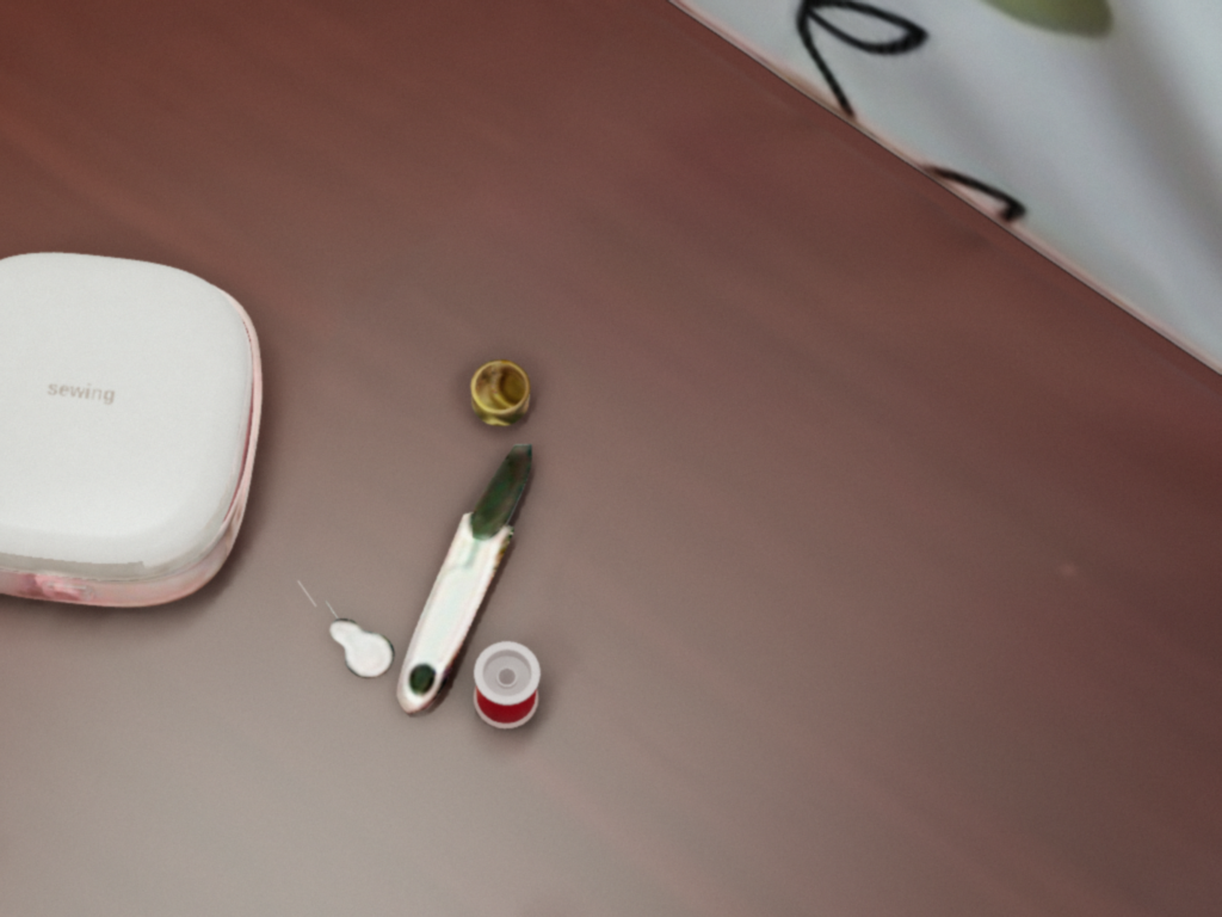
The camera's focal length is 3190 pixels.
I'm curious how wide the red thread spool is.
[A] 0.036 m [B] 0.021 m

[B]

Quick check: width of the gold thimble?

0.021 m.

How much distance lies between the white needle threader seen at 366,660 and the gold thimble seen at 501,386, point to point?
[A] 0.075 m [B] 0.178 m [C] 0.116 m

[C]

